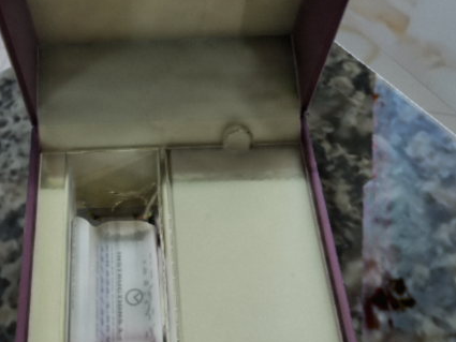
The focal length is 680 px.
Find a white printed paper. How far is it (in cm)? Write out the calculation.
Position in the image: (96, 326)
Endpoints: (68, 290), (159, 290)
Span in the image = 159 − 68 = 91 px
Actual span ≈ 3.5 cm
Depth = focal length × actual span ÷ span in the image = 680 × 3.5 ÷ 91 = 26.2 cm
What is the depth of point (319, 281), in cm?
23.6
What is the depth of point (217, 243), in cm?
24.5
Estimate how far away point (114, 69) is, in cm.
27.3
